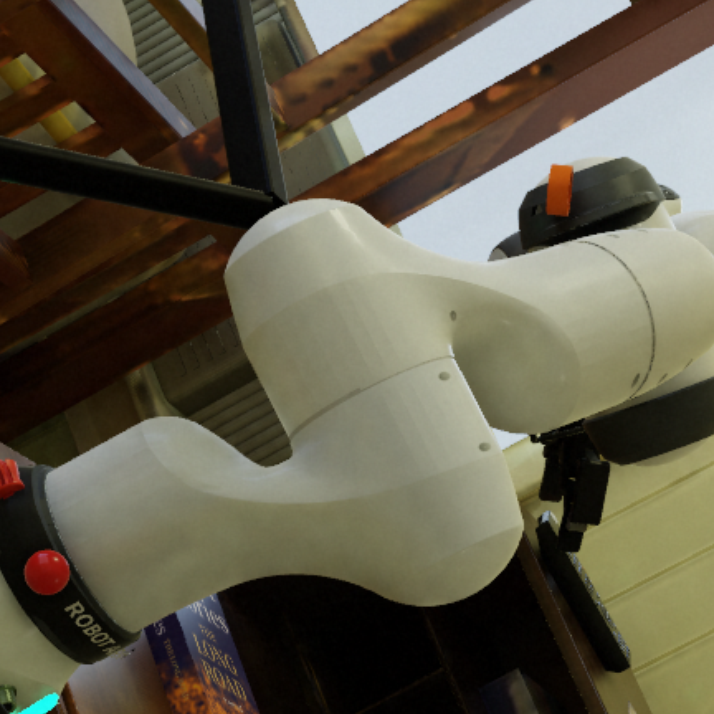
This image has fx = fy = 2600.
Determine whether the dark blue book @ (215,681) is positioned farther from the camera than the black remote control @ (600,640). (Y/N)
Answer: N.
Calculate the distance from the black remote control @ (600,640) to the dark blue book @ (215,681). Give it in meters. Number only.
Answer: 0.48
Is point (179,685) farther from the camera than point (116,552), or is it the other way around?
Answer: point (179,685)
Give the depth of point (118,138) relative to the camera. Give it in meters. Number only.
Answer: 2.56
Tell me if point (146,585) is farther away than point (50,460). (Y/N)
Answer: N.
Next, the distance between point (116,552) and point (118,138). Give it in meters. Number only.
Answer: 1.10
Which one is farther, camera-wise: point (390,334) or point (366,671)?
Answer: point (366,671)
